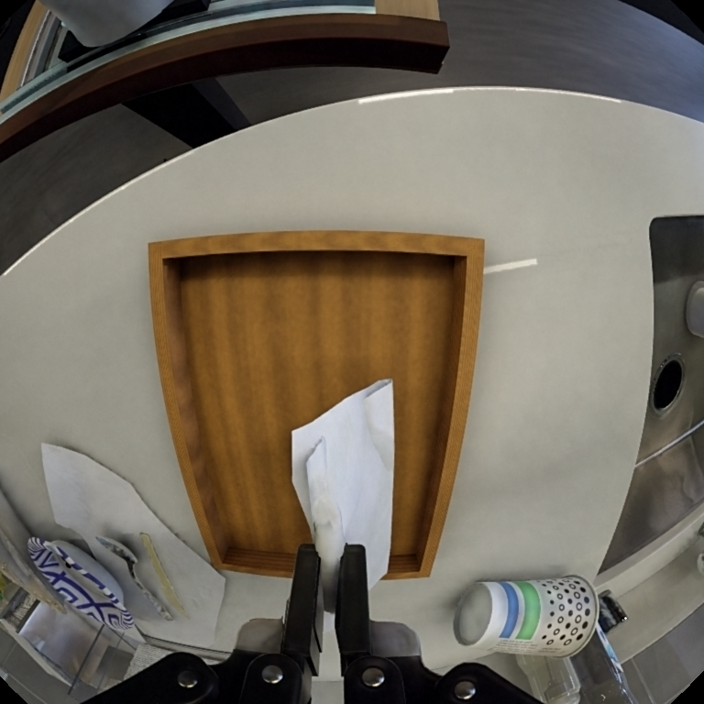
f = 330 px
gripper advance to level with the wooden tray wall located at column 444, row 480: 7 centimeters
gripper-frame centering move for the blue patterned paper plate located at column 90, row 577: left by 24 centimeters, then down by 17 centimeters
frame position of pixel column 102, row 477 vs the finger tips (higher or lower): higher
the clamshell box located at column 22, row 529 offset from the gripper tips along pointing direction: 8 centimeters
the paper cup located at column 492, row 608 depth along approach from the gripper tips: 5 centimeters
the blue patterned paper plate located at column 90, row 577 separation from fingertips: 31 centimeters
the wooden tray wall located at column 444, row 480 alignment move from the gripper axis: right by 6 centimeters, then down by 2 centimeters
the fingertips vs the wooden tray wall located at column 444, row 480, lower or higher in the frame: lower
